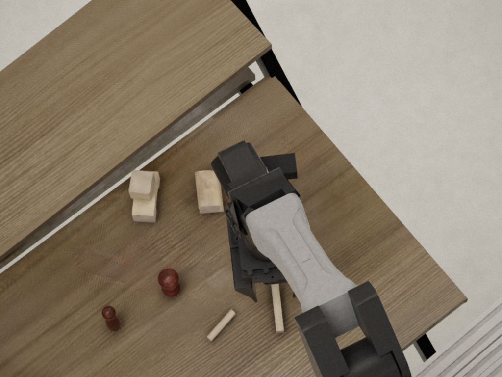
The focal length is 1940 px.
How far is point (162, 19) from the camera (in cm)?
251.8
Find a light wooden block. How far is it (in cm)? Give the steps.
Pixel: (209, 194)
Endpoints: (206, 170), (211, 212)
Apparent span = √((211 − 206)² + (212 − 170)²) = 42 px
True span ≈ 5.6 cm
Depth = focal length × true span ÷ apparent span = 1940 × 5.6 ÷ 42 = 258.7 cm
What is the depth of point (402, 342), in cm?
250.5
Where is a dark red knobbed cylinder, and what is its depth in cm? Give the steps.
Pixel: (165, 278)
Endpoints: (161, 286), (178, 278)
Apparent span = √((178 − 161)² + (286 − 278)²) = 19 px
True span ≈ 2.5 cm
Depth = focal length × true span ÷ apparent span = 1940 × 2.5 ÷ 19 = 255.3 cm
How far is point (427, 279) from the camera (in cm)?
253.1
